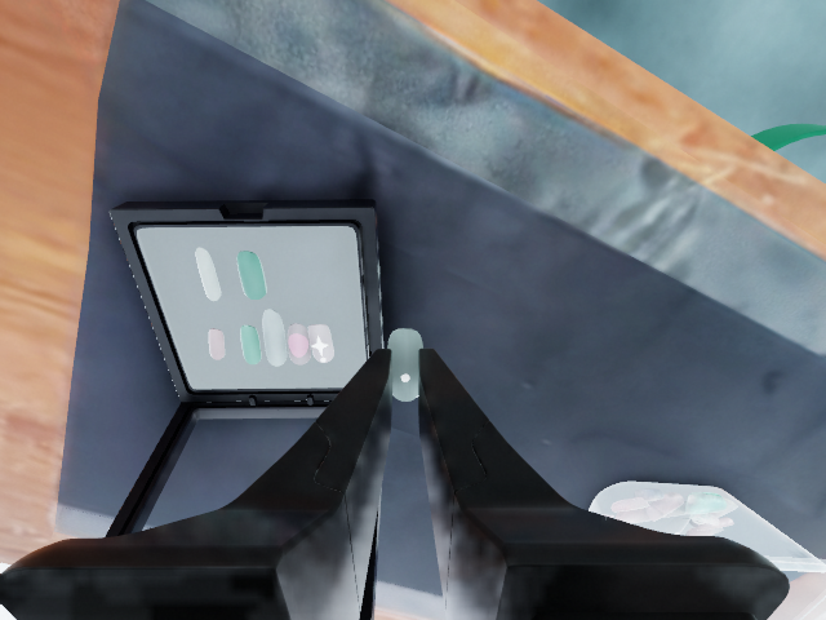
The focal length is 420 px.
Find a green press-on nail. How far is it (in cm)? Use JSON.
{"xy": [247, 333], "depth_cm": 17.2}
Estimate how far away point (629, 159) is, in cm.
15.0
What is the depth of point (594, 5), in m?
0.734
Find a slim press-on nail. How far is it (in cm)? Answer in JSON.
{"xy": [203, 260], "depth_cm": 15.5}
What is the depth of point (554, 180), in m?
0.154
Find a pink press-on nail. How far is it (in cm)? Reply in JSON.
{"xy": [298, 336], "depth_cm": 17.2}
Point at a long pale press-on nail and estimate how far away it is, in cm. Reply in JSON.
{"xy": [275, 357], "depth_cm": 17.7}
